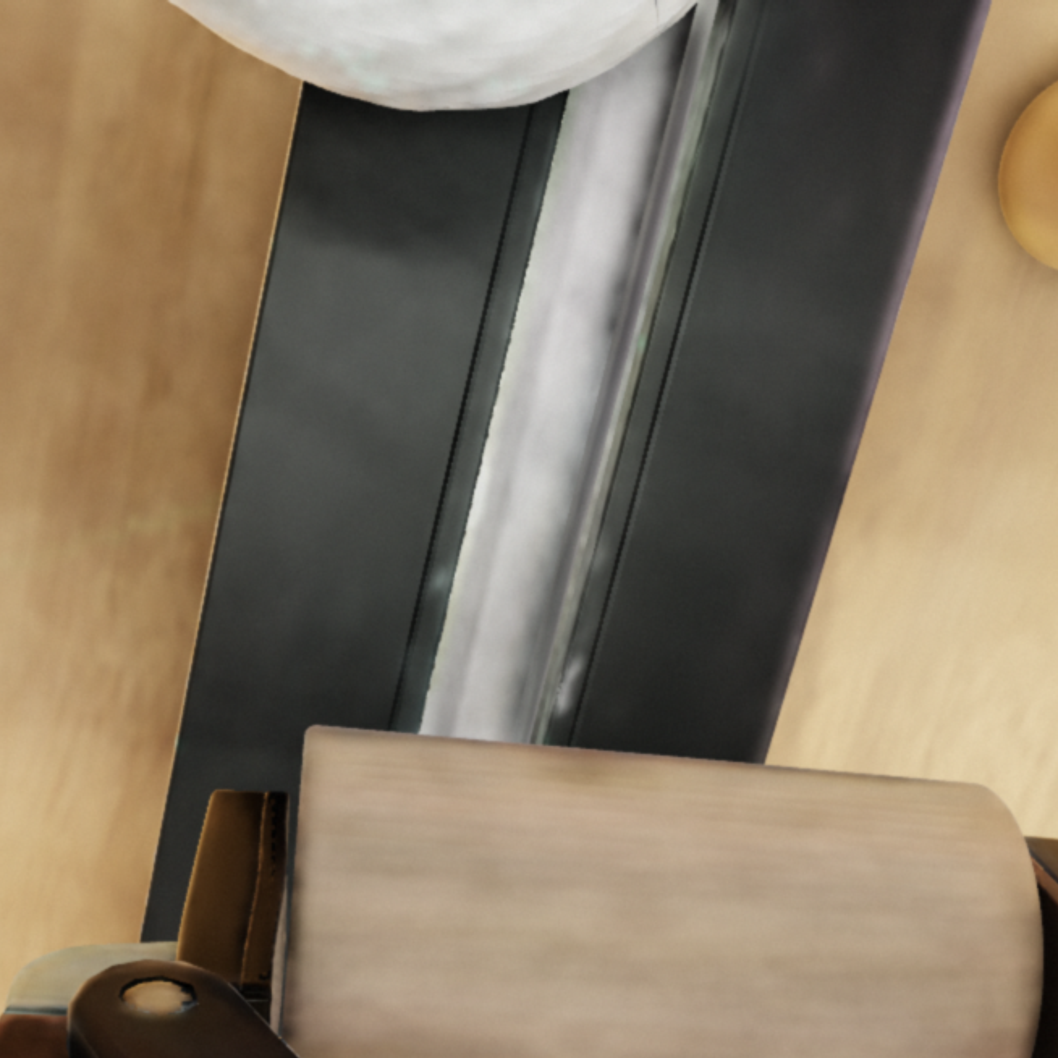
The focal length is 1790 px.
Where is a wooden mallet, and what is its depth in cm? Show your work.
Location: (921, 1008)
Endpoints: (286, 970), (1036, 1036)
Span in the image = sqrt((1036 - 286)^2 + (1036 - 970)^2) = 753 px
Real span: about 6.2 cm
Depth = focal length * real span / span in the image = 1790 * 6.2 / 753 = 14.7 cm
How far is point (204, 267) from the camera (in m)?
0.242
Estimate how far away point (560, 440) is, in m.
0.205
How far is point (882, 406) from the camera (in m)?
0.251
